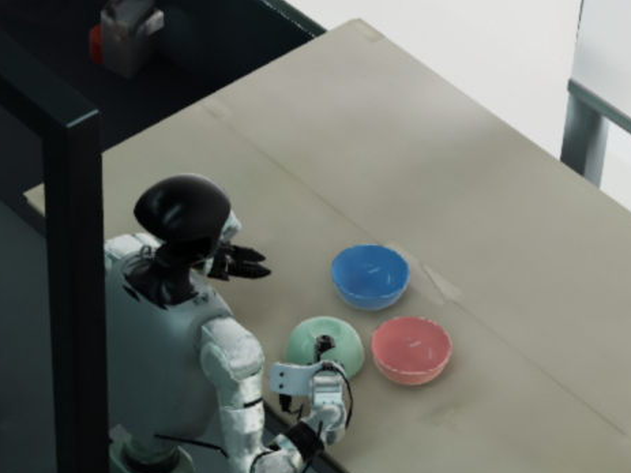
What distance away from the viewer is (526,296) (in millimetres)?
4506

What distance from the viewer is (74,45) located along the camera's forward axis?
20.223ft

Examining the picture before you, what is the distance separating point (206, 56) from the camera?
6012 mm

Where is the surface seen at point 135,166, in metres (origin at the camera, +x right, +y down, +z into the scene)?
(-0.321, -0.124, 4.712)

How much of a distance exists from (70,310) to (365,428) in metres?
1.286

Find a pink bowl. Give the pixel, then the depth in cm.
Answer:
(395, 356), 438.0 cm

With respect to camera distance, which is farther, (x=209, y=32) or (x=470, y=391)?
(x=209, y=32)

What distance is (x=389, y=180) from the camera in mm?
4711

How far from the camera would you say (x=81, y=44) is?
6169 mm

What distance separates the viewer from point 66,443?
3.234 metres

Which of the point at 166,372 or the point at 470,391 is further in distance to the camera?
the point at 470,391

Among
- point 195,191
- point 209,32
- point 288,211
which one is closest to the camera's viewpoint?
point 195,191

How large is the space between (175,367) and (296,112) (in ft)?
3.110

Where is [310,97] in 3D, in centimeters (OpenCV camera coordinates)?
(-1.0, -25.7, 487.1)

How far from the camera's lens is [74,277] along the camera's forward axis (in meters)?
3.019

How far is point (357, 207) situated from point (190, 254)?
0.686 metres

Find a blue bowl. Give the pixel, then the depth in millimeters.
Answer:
[375,265], 4517 millimeters

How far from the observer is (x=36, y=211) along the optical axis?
4.636 m

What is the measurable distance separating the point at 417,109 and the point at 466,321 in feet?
1.818
